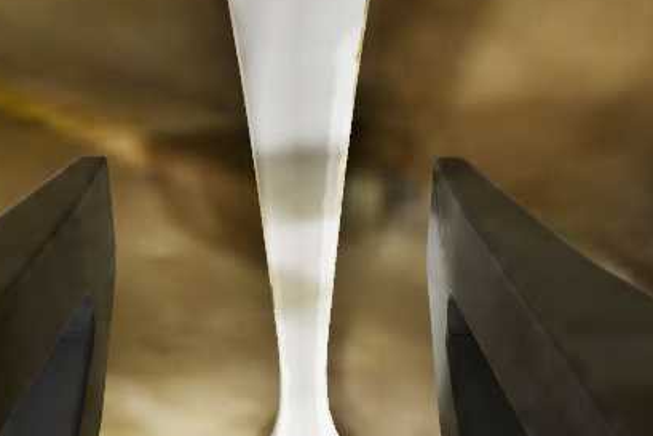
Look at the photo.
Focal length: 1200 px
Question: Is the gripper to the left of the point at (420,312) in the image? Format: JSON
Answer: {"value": true}

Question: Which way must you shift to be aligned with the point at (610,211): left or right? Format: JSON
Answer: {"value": "right"}

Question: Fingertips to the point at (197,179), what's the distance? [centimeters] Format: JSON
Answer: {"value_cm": 1.0}

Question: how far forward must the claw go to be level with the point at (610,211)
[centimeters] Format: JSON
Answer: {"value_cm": 0.6}

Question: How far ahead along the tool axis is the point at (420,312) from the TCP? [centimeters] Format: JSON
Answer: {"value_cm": 1.0}

